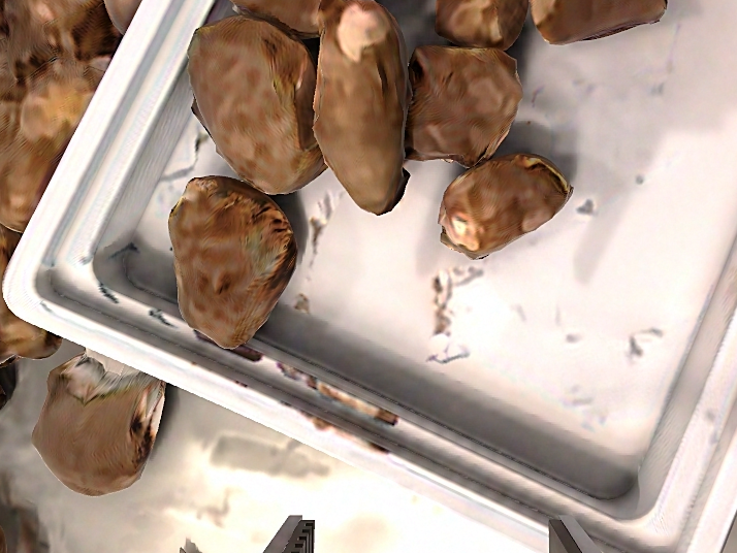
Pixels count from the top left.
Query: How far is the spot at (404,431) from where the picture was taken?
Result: 224 mm.
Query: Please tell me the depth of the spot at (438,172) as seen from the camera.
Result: 249 mm.
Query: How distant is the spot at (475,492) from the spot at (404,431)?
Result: 36 mm.
